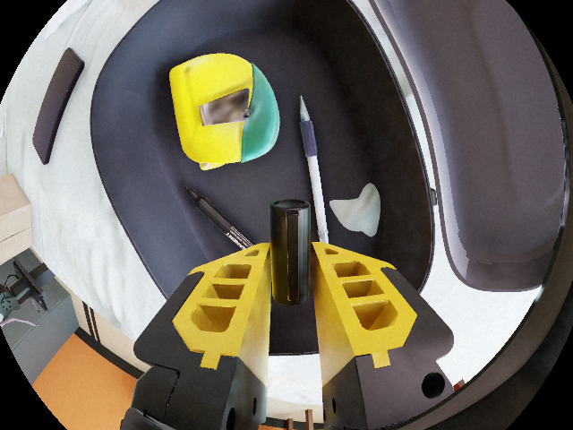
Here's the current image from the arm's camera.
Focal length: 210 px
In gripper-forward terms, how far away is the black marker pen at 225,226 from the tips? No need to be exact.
about 7 centimetres
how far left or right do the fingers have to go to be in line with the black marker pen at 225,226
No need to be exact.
left 5 centimetres
